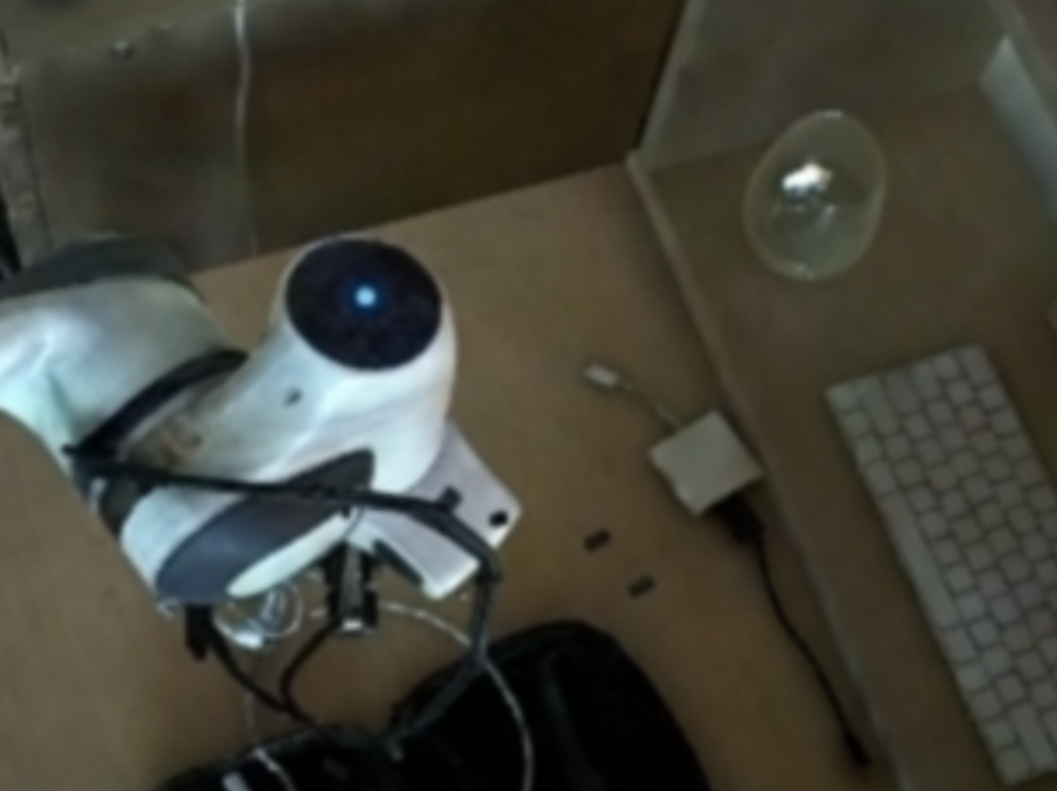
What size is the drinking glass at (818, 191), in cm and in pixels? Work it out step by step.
Real size ≈ 11.1 cm
Edge pixels: (779, 272), (855, 119)
Apparent size = sqrt((855 - 779)^2 + (272 - 119)^2) = 171 px
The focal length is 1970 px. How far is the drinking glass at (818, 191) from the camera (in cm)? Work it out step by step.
Depth = focal length * real size / apparent size = 1970 * 11.1 / 171 = 127.9 cm
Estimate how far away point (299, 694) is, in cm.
120.1
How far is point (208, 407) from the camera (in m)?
0.851
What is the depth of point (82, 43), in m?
1.430
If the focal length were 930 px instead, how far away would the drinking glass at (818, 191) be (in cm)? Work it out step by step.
Depth = focal length * real size / apparent size = 930 * 11.1 / 171 = 60.4 cm
